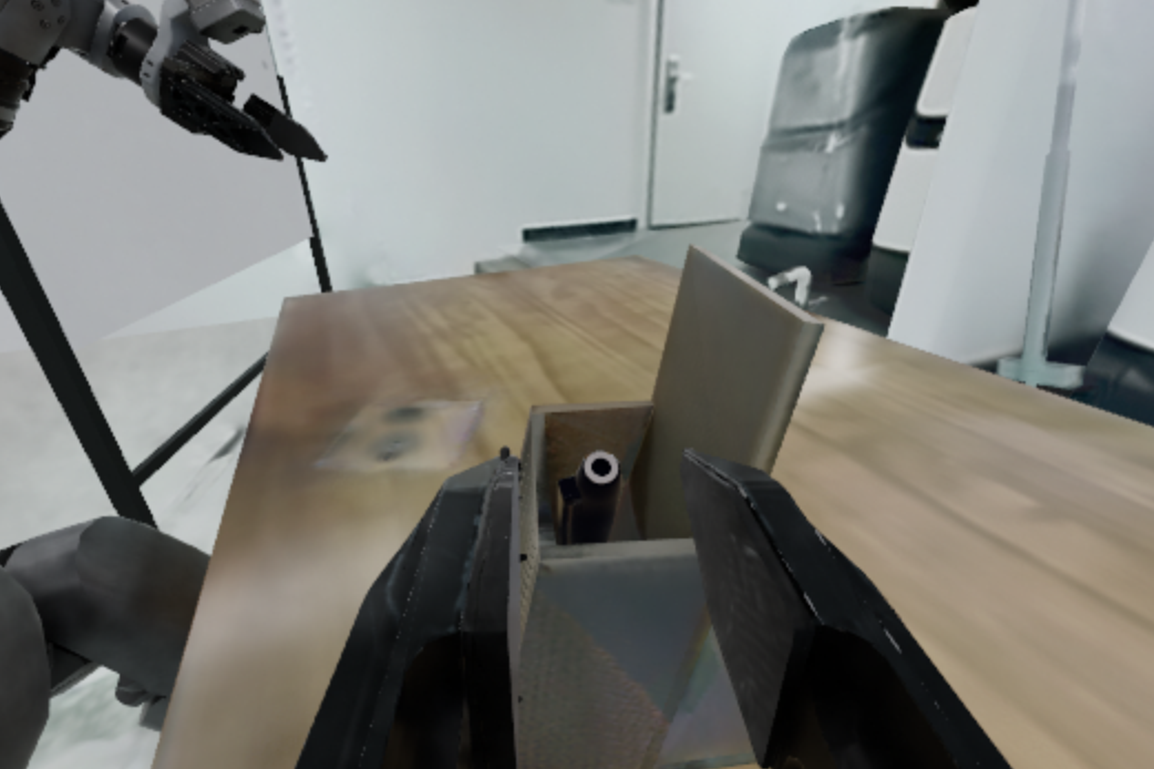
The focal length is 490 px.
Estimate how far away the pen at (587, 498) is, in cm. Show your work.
Real size ≈ 1.3 cm
Endpoints: (558, 498), (620, 498)
Size in pixels = 620 - 558 = 62 px
Distance = focal length × real size / size in pixels = 490 × 1.3 / 62 = 10.3 cm
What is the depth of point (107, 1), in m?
0.364
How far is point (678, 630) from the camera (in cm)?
13.3
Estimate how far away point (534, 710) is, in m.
0.142
